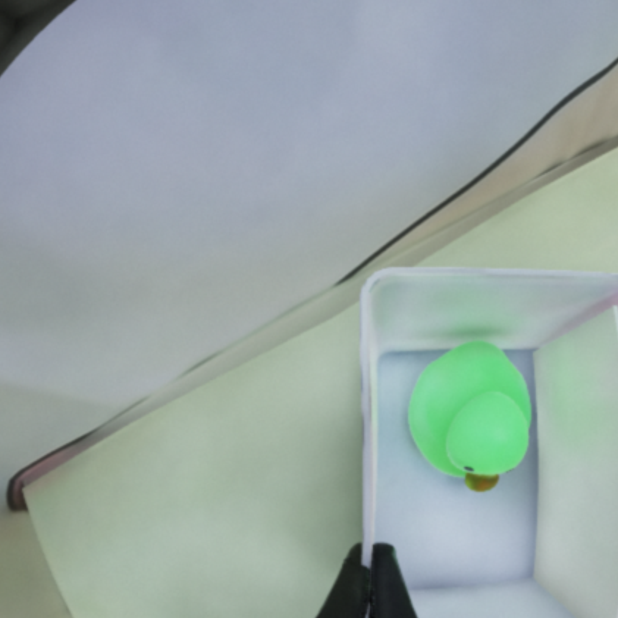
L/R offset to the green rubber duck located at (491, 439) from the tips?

right by 3.3 cm

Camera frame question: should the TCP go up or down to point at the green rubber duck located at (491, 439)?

up

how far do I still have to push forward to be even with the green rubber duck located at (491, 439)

2.4 cm

